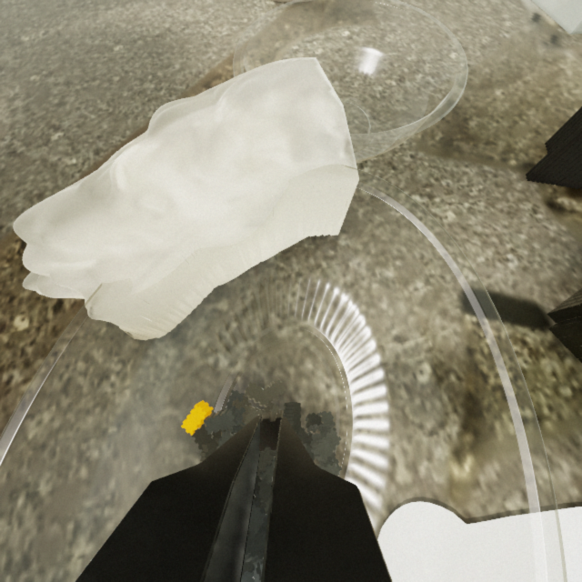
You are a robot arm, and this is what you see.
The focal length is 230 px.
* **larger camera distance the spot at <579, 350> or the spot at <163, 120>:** the spot at <579, 350>
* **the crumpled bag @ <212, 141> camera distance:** 8 centimeters
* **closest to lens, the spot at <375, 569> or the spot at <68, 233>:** the spot at <375, 569>
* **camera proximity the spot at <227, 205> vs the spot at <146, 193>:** the spot at <146, 193>
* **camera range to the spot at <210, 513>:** 3 centimeters
